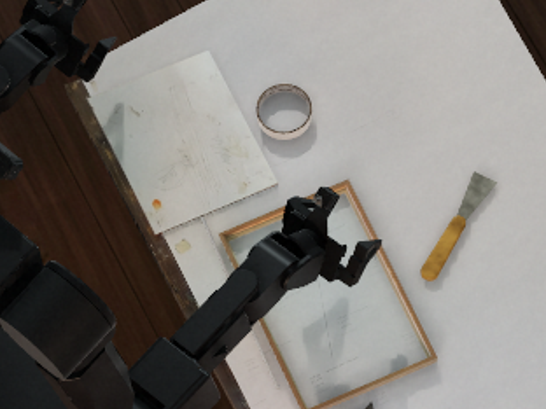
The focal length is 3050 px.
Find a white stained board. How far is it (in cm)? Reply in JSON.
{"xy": [188, 159], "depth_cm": 460.7}
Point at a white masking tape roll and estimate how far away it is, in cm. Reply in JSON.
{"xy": [289, 86], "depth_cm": 463.2}
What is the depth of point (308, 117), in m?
4.607
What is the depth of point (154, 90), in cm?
465.7
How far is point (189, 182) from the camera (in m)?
4.591
